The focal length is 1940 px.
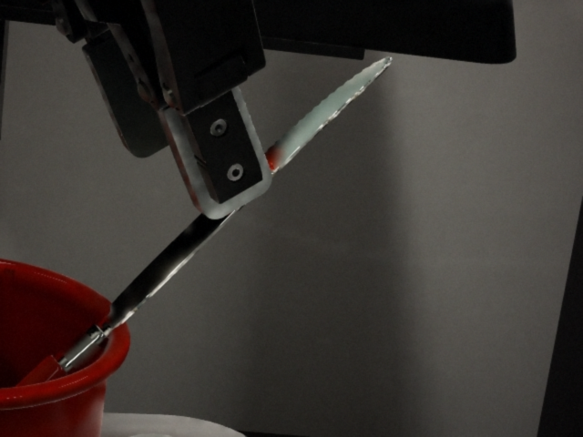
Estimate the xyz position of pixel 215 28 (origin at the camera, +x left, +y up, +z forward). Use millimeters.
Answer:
(18, 44, 452)

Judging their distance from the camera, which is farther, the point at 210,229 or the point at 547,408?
the point at 547,408

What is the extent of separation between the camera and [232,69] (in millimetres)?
466

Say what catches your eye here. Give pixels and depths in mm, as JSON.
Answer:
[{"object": "red-handled knife", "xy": [148, 286], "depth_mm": 535}]

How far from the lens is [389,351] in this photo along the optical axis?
203.0cm

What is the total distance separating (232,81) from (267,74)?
4.748 feet

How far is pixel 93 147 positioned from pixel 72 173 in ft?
0.112

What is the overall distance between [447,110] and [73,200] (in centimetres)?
38.5

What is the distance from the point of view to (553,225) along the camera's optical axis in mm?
1990

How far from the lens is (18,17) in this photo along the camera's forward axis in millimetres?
720

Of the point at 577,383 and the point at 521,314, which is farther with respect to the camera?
the point at 521,314

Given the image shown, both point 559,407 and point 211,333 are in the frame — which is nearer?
point 559,407

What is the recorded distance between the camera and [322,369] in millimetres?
2032

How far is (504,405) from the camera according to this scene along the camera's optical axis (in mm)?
2062

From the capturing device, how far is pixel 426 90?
192.8 cm

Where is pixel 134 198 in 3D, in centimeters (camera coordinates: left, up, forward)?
(15.8, 2.0, 194.9)

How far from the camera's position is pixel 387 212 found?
197.3 cm

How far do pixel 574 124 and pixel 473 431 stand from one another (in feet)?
1.164
